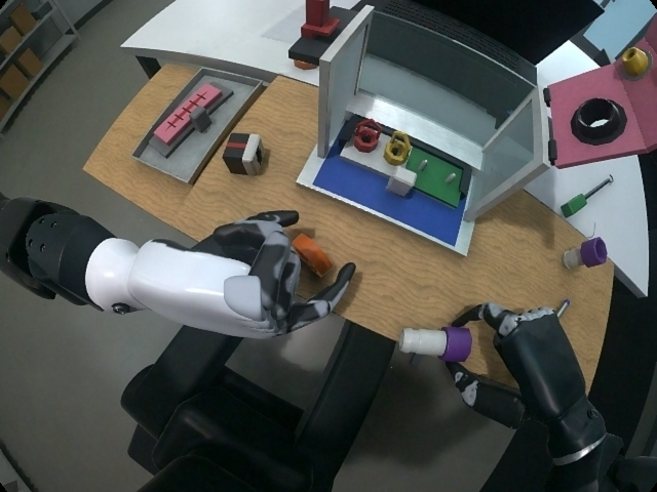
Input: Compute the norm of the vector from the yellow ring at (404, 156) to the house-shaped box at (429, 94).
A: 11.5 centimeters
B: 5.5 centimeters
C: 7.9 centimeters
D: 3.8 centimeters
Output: C
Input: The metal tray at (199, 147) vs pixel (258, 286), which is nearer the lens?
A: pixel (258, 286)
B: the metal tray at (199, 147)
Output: A
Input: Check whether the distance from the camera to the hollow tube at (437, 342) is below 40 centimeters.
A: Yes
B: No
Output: A
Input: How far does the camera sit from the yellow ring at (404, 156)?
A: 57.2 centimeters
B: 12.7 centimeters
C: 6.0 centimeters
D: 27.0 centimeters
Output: D
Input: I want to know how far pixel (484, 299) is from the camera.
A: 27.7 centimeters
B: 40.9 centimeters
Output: A
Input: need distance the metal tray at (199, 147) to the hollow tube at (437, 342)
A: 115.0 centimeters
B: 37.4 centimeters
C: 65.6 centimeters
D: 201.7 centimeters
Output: B
